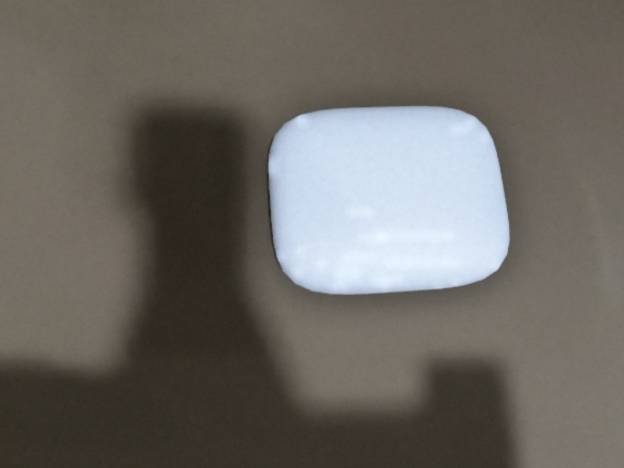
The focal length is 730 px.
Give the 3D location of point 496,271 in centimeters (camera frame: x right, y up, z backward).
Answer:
(4.8, -1.0, -18.6)

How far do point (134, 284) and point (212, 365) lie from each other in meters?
0.028

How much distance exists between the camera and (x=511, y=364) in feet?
0.590

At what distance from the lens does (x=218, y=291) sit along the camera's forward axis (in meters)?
0.181

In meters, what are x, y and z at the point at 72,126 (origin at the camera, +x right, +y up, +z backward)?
(-0.062, 0.028, -0.193)

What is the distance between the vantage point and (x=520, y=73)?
0.202m

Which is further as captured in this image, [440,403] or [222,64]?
[222,64]

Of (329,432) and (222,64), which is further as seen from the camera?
(222,64)

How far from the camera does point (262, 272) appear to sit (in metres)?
0.182

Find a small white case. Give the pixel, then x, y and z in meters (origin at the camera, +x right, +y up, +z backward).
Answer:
(415, 163), at (0.025, 0.017, -0.175)

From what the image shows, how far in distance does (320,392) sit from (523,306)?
0.185 feet

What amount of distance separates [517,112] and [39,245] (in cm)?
13.0

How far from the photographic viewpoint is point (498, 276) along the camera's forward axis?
0.185 metres

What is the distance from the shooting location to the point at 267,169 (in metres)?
0.190

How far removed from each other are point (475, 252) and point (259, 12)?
0.300 feet

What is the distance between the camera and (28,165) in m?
0.190

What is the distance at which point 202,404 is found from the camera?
0.174 m
